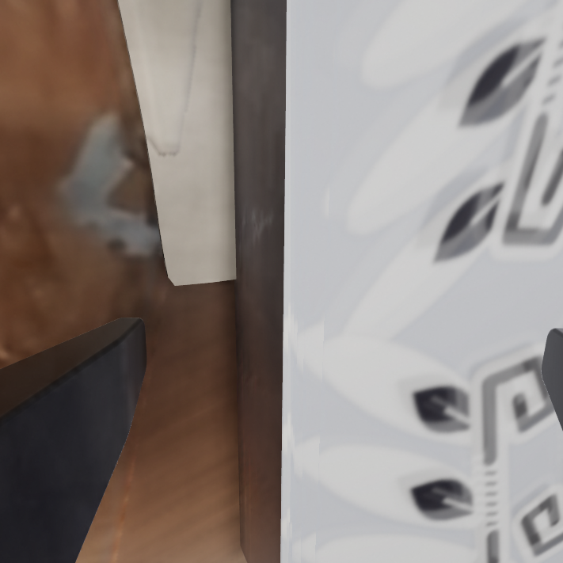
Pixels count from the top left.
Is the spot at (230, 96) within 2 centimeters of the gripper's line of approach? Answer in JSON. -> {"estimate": false}
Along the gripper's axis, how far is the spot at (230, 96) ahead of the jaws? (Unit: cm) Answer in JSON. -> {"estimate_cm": 4}
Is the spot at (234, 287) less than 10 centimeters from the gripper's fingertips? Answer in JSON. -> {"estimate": true}
